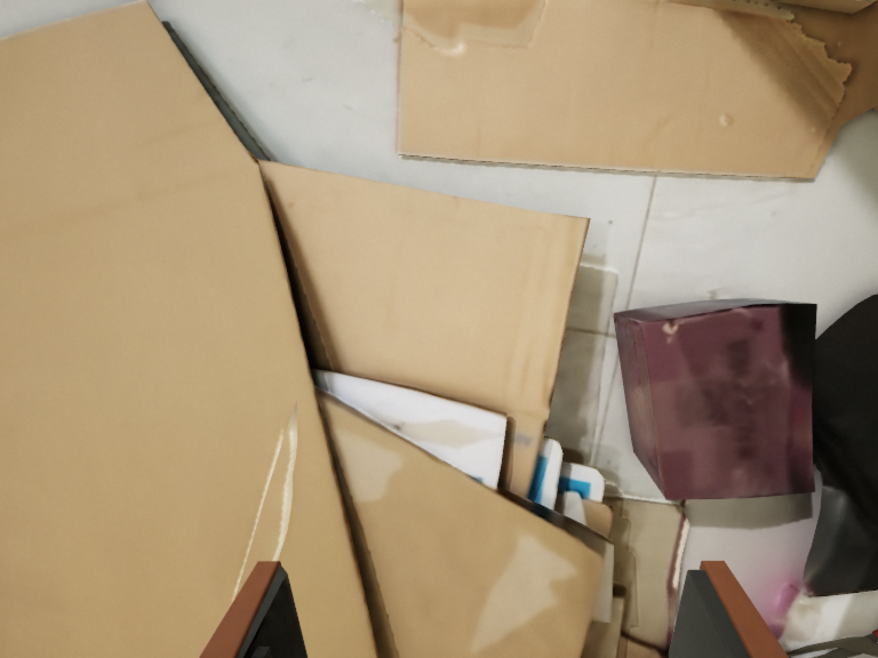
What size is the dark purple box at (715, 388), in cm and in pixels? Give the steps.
True span ≈ 14.1 cm
Edge pixels: (714, 299), (718, 498)
Span in the image = √((718 − 714)² + (498 − 299)²) = 199 px
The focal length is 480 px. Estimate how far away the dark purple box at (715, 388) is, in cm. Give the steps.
Depth = focal length × true span ÷ span in the image = 480 × 14.1 ÷ 199 = 34.0 cm
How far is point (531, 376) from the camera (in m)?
0.336
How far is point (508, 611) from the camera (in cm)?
32.1
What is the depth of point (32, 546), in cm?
32.9
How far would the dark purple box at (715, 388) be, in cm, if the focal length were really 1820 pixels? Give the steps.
Depth = focal length × true span ÷ span in the image = 1820 × 14.1 ÷ 199 = 129.0 cm
